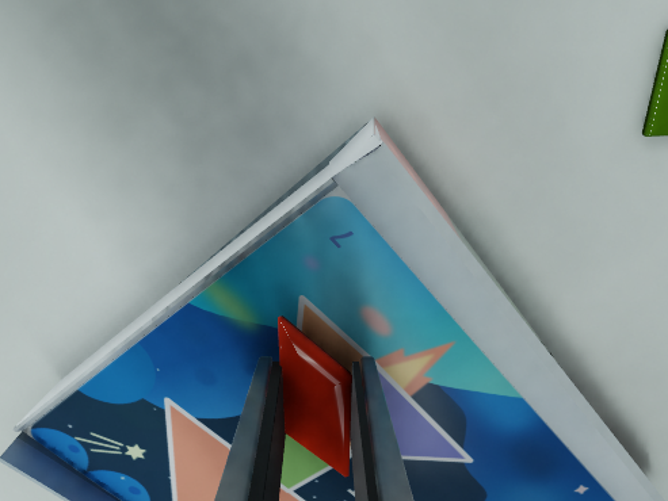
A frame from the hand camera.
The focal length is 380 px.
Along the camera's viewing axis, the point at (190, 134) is 11.8 centimeters out.
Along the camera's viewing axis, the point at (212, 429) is 13.3 centimeters out.
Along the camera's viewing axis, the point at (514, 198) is 12.8 centimeters out.
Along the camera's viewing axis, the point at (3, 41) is 10.6 centimeters out.
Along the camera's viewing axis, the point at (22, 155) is 11.9 centimeters out.
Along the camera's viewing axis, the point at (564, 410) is 12.6 centimeters out.
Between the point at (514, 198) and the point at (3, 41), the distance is 16.3 centimeters.
